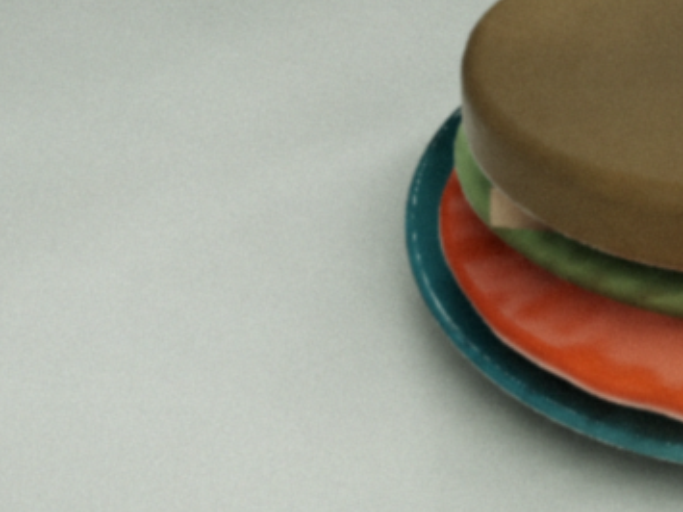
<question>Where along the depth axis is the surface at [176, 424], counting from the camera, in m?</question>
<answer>The depth is 0.209 m.</answer>
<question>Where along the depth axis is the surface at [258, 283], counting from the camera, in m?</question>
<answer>The depth is 0.229 m.</answer>
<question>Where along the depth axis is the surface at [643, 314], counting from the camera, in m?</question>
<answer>The depth is 0.187 m.</answer>
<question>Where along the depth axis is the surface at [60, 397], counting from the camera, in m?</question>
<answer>The depth is 0.215 m.</answer>
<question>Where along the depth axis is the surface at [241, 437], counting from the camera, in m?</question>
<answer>The depth is 0.206 m.</answer>
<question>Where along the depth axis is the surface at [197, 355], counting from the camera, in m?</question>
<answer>The depth is 0.219 m.</answer>
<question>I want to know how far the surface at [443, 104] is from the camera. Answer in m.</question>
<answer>Its depth is about 0.259 m.</answer>
